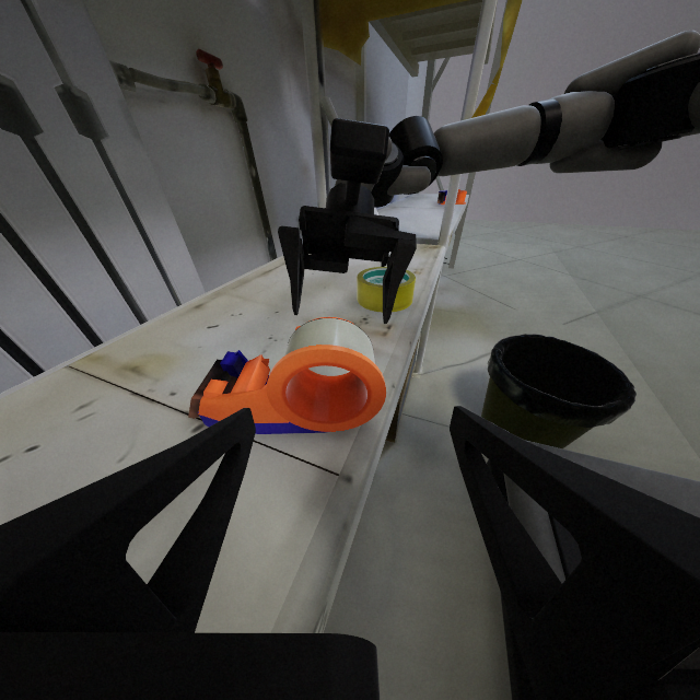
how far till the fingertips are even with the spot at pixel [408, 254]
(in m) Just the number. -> 0.173
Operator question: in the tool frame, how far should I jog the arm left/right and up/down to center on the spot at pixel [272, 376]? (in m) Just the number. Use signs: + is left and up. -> 0.055, -0.018
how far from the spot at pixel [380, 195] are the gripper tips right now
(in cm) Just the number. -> 29.6
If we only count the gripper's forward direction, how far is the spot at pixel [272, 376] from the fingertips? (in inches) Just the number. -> 2.4
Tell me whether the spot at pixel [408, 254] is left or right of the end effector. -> right
